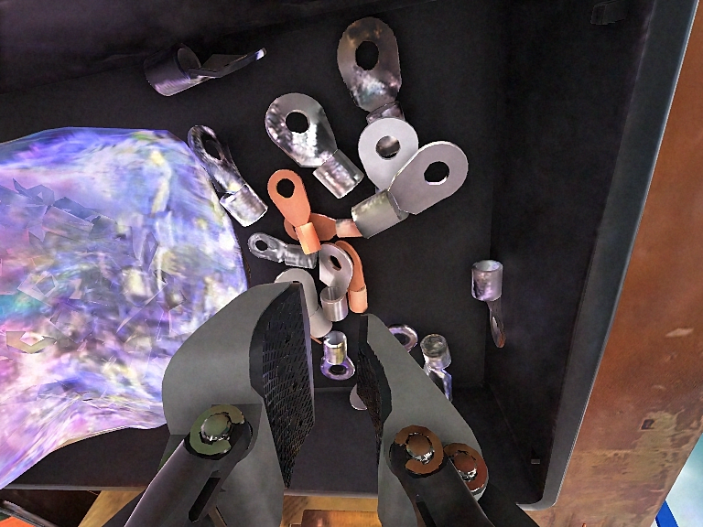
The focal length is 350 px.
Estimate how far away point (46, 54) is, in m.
0.113
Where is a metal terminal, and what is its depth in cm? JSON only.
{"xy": [167, 78], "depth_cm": 12.1}
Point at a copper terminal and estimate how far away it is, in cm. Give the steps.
Location: (297, 217)
Opposite edges: (279, 170), (307, 254)
Size in the image = sqrt((307 - 279)^2 + (254 - 170)^2) = 89 px
Real size ≈ 3.8 cm
Depth = focal length * real size / size in the image = 350 * 3.8 / 89 = 14.9 cm
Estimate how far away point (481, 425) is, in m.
0.201
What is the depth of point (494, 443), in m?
0.193
